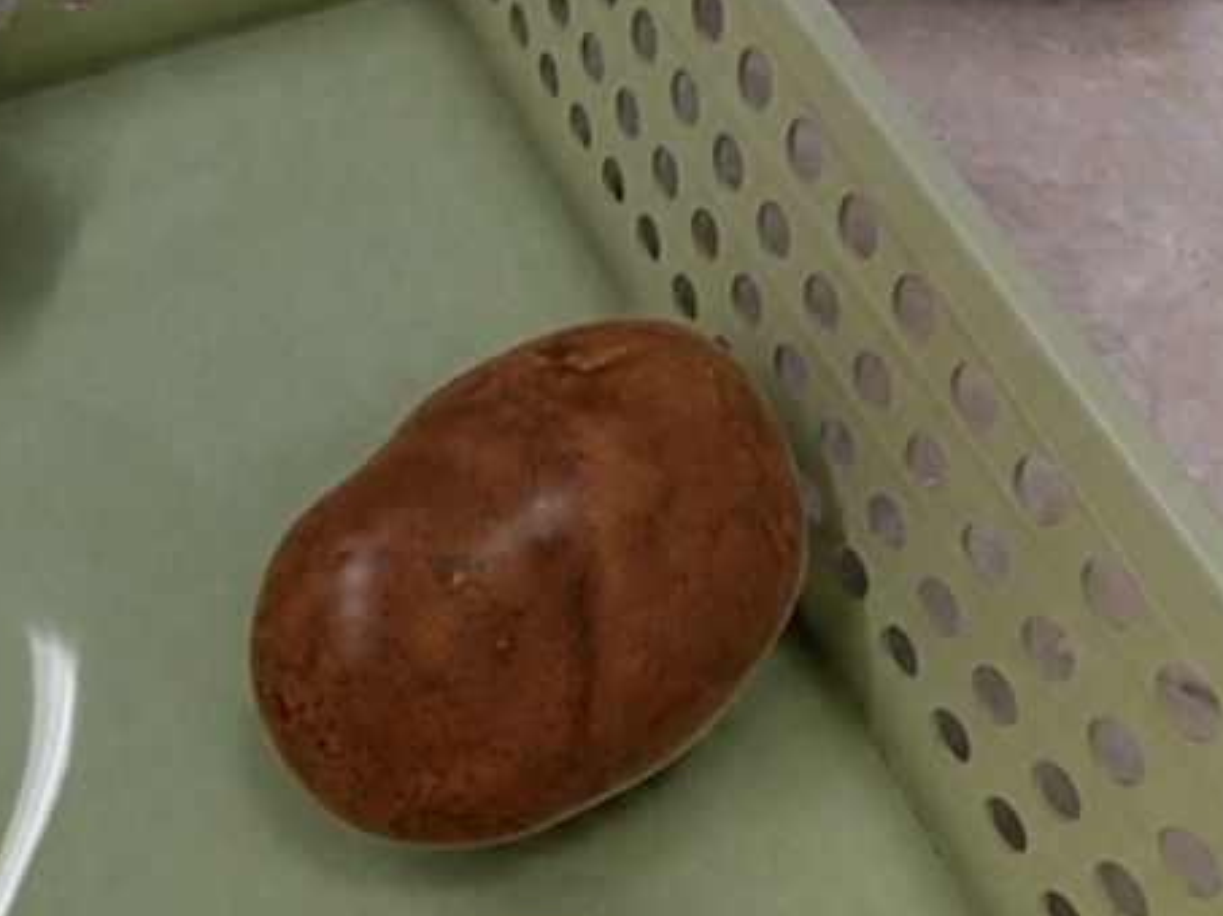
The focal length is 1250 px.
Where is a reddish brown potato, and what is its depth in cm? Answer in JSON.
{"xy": [422, 693], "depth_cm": 15.6}
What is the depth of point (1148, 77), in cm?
28.2
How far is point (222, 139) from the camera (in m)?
0.26
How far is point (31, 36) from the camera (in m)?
0.26
